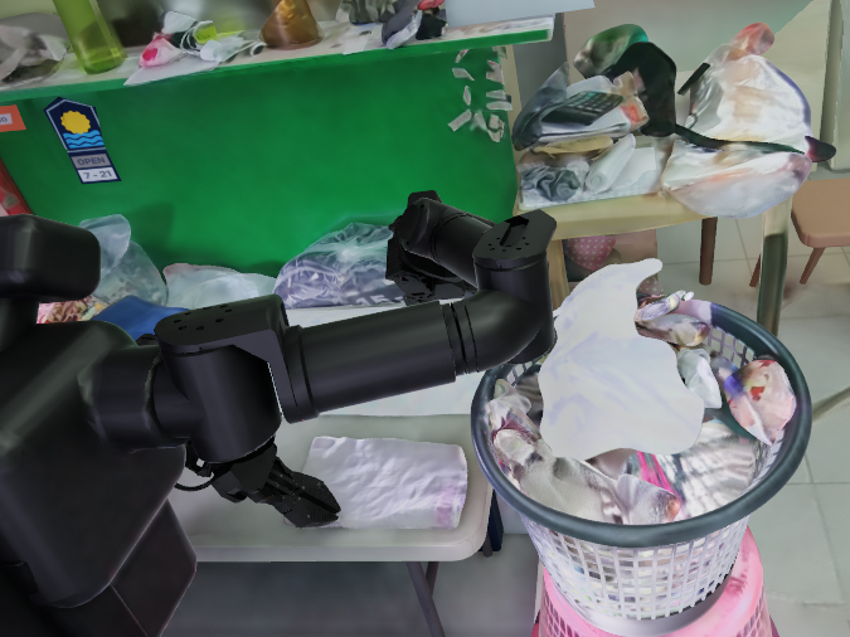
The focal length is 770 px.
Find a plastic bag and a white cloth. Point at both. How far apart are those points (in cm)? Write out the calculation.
Plastic bag: at (724, 175), depth ≈ 147.1 cm
White cloth: at (592, 385), depth ≈ 100.2 cm
Difference across the image ≈ 44.8 cm
Depth difference = 147.1 − 100.2 = 46.9 cm
Straight-line distance = √(difference across the image² + depth difference²) = √(44.8² + 46.9²) = 64.9 cm
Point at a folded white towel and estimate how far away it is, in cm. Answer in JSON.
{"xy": [392, 486], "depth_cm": 121.3}
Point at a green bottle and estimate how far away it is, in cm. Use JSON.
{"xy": [64, 3], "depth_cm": 147.5}
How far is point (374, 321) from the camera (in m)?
0.744
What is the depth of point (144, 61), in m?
1.539
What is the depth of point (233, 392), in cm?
70.2
